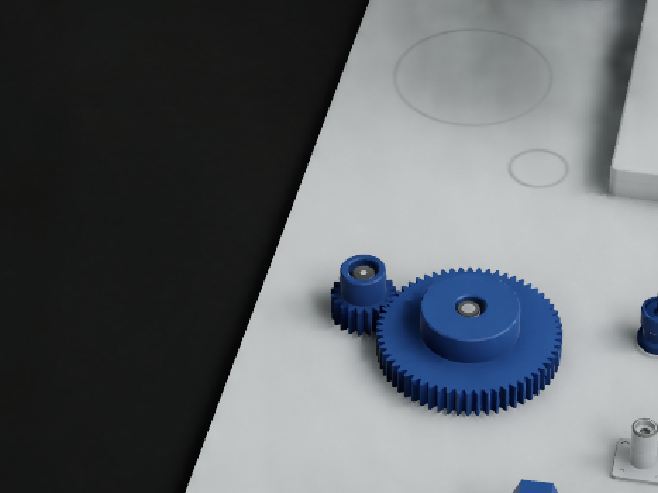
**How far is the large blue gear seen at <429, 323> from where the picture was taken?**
0.756m.

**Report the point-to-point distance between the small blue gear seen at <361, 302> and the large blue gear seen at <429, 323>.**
0.031m.

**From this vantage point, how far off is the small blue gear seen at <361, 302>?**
0.777m.

